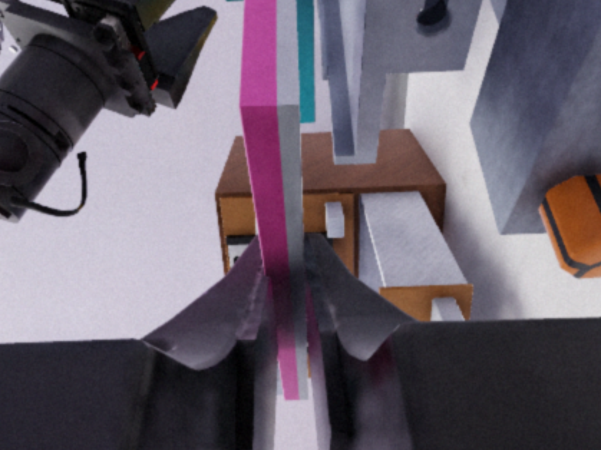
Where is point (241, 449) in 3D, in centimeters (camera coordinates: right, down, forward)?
(-0.8, 3.2, 7.7)

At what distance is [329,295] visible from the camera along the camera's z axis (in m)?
0.10

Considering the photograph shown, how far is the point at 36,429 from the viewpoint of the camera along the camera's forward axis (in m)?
0.03

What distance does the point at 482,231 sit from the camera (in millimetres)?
393

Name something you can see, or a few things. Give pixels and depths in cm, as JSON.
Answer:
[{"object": "platen", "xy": [274, 199], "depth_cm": 8.9}]

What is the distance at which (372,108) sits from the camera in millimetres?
218

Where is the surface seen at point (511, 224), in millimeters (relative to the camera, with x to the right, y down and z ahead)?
(84, 0, 218)

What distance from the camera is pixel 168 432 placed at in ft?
0.14

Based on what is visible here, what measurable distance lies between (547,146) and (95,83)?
10.71 inches

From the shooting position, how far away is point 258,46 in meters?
0.08

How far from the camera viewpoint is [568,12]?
0.16 meters

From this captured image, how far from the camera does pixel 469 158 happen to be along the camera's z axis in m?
0.42

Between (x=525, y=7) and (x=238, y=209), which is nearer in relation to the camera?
(x=525, y=7)

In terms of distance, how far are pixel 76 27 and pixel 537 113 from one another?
0.873 feet

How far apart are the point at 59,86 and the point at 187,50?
0.10 m

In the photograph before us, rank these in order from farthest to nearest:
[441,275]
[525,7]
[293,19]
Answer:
[441,275] → [525,7] → [293,19]

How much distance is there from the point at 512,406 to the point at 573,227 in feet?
0.54

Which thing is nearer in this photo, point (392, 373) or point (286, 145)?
point (392, 373)
